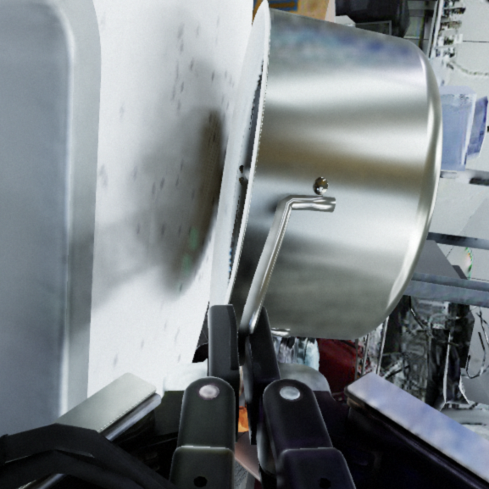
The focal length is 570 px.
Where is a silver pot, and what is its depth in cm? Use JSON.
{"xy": [302, 173], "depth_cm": 16.7}
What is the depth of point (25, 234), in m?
0.155
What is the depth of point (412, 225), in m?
0.172
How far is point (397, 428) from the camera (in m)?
0.118
